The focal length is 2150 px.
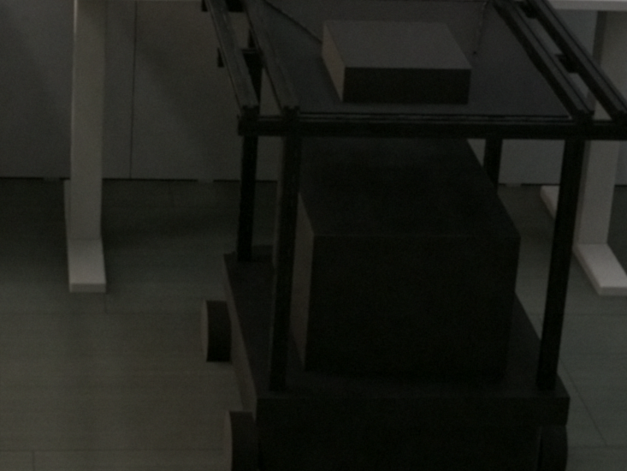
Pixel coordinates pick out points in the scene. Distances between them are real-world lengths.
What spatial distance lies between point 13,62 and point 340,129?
168.7 cm

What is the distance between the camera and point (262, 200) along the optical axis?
533.1cm

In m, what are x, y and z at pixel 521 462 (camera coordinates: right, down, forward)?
(0.392, 0.428, 4.072)

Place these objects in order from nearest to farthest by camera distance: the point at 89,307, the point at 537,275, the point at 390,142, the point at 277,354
the point at 277,354
the point at 390,142
the point at 89,307
the point at 537,275

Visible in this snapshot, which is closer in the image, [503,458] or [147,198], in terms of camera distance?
[503,458]

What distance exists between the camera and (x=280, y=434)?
3988mm

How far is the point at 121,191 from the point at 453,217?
1.504 meters

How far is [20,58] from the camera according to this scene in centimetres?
522.2

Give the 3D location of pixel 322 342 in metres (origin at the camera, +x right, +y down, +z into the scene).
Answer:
(0.017, 0.199, 3.992)

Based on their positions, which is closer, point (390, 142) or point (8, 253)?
point (390, 142)

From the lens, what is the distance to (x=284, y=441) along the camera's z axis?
13.089ft

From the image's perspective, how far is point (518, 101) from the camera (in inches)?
152.55

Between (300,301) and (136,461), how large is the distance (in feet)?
1.447

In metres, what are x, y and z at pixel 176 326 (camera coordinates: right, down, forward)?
(-0.297, 0.197, 4.651)

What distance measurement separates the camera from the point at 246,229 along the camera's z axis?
4427mm

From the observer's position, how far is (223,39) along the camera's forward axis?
4010mm

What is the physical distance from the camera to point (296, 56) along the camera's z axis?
4021 millimetres

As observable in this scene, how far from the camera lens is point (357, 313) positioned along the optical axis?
13.046 feet

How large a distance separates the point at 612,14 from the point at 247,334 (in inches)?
51.81

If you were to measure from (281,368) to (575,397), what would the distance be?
82.4 centimetres

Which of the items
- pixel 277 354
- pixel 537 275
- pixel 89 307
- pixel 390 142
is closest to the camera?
pixel 277 354

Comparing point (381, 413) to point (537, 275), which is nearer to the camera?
point (381, 413)
